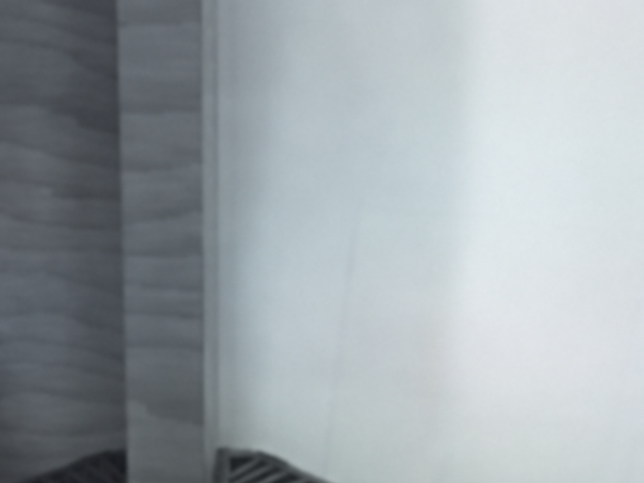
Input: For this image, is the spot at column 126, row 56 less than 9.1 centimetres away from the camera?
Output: Yes.
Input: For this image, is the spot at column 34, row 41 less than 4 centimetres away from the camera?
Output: No.
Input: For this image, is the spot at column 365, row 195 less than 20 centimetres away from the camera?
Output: Yes.
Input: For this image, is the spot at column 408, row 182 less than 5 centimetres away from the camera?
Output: No.
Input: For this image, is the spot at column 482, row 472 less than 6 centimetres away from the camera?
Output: No.
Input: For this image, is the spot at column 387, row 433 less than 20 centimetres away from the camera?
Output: Yes.
